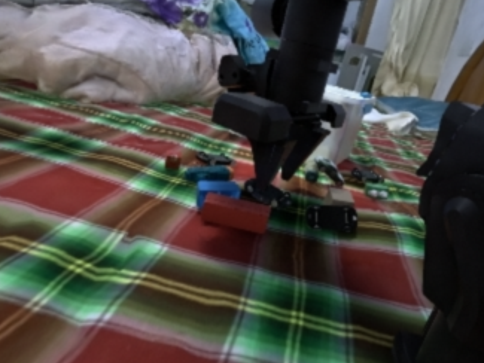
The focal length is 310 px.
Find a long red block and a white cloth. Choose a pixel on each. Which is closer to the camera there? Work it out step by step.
Long red block: at (228, 209), depth: about 30.6 cm
White cloth: at (404, 119), depth: about 109.4 cm
Comparison: 30.6 < 109.4
Answer: long red block
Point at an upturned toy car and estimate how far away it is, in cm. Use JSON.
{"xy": [337, 222], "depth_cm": 33.8}
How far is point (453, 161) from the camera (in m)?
0.143
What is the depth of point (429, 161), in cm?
15.6
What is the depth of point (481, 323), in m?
0.118
